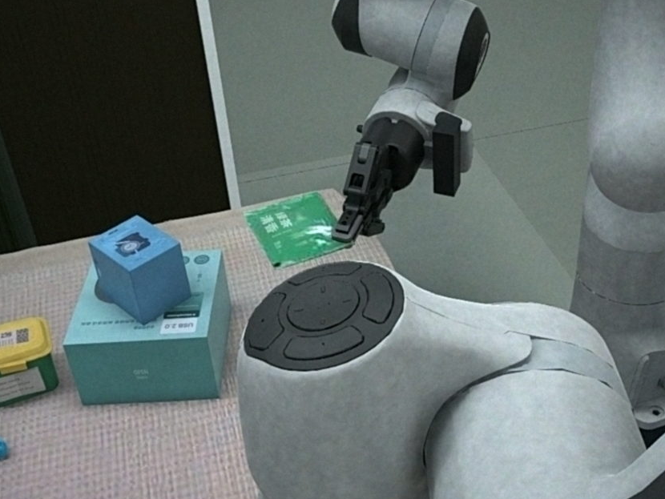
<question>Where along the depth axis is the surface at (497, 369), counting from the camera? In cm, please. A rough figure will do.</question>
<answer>Roughly 39 centimeters</answer>
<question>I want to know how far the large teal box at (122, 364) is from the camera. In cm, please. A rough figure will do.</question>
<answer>Roughly 103 centimeters</answer>
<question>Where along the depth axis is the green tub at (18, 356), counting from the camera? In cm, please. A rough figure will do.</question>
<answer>Roughly 104 centimeters</answer>
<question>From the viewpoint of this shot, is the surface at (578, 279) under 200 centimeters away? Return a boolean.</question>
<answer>True</answer>
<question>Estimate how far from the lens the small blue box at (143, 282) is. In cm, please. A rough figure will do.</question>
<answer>Roughly 100 centimeters</answer>
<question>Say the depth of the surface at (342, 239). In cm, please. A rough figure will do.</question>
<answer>Roughly 95 centimeters</answer>
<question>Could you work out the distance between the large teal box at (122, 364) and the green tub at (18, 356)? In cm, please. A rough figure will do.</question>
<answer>Roughly 12 centimeters</answer>
